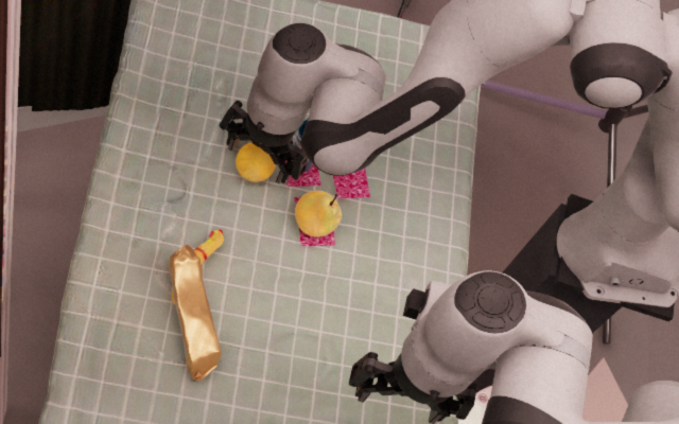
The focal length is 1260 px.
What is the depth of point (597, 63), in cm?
149.0
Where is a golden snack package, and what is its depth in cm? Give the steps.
Location: (191, 281)
Edges: (182, 246), (207, 375)
Size in the image = √((207 - 182)² + (375 - 246)²) = 131 px
True size ≈ 19.1 cm
Depth = focal length · true size / size in the image = 1260 · 19.1 / 131 = 183.7 cm
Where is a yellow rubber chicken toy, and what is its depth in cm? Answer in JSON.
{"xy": [214, 243], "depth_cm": 190.8}
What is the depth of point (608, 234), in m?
1.958
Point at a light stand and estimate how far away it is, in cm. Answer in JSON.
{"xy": [608, 126], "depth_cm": 292.9}
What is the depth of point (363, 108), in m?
1.707
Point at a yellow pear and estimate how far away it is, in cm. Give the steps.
Location: (321, 209)
Edges: (294, 213), (341, 213)
Size in the image = 341 - 294 = 47 px
True size ≈ 7.3 cm
Depth = focal length · true size / size in the image = 1260 · 7.3 / 47 = 195.7 cm
